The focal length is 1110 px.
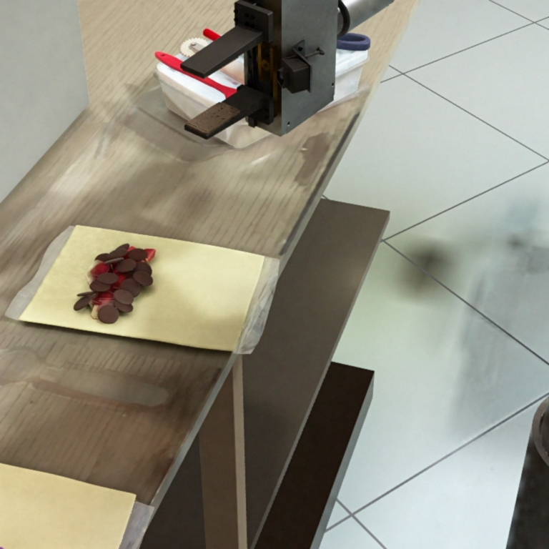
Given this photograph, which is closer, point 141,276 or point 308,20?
point 308,20

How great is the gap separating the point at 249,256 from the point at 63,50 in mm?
377

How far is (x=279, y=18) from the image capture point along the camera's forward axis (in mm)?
942

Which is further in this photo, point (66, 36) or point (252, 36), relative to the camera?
point (66, 36)

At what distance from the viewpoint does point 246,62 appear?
98.8 centimetres

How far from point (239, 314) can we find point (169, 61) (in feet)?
1.46

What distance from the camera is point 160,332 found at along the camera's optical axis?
1.13m

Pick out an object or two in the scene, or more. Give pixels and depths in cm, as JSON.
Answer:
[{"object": "brown chocolate chips", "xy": [125, 297], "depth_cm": 115.6}, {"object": "white plastic box", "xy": [170, 94], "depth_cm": 145.1}]

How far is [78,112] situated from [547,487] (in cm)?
76.2

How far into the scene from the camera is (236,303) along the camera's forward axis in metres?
1.17

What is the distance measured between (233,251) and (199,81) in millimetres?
293

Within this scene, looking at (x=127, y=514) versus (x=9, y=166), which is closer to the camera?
(x=127, y=514)

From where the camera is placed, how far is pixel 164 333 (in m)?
1.13

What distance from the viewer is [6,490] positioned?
969 mm

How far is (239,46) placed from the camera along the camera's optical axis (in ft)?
3.04

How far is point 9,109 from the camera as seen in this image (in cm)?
127.1

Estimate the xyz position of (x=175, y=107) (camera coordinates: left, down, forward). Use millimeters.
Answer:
(131, -220, 1462)

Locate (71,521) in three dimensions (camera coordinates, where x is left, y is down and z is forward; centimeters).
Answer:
(17.4, 21.1, 94.7)
